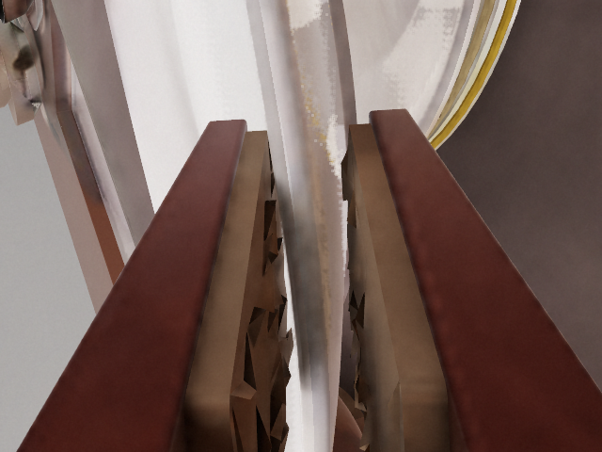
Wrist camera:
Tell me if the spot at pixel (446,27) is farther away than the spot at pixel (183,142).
no

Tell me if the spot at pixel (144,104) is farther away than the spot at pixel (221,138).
yes

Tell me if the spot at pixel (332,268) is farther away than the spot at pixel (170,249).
yes

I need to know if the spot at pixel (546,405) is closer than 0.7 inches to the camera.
no

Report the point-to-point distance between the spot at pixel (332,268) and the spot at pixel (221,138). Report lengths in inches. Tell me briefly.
About 0.6 inches.

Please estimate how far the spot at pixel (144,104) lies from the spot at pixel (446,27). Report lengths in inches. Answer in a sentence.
It comes to 4.1 inches.

